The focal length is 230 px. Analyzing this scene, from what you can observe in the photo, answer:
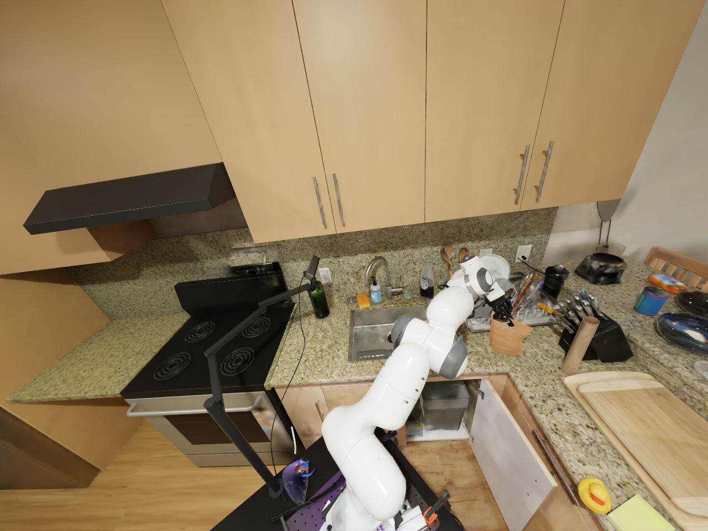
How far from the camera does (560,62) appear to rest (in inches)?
28.89

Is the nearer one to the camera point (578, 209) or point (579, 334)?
point (579, 334)

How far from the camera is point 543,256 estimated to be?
1400 millimetres

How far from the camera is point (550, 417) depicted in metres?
0.823

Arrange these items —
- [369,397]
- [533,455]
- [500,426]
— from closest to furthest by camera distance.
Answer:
[369,397] < [533,455] < [500,426]

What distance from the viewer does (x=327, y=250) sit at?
4.667 ft

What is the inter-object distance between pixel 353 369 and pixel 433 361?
23.59 inches

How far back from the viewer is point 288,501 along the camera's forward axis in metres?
0.814

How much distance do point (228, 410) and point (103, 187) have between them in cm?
107.8

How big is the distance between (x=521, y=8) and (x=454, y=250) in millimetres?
990

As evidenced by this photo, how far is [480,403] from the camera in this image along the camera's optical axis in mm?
1165

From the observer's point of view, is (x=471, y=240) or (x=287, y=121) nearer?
(x=287, y=121)

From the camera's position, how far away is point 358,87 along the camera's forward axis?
0.781m

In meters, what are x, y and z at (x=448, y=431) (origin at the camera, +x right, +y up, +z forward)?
(0.598, -1.050, 1.457)

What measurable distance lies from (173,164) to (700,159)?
244.3 cm

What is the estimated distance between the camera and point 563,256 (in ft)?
4.653

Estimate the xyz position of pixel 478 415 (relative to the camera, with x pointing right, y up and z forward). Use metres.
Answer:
(0.659, -0.793, 1.214)
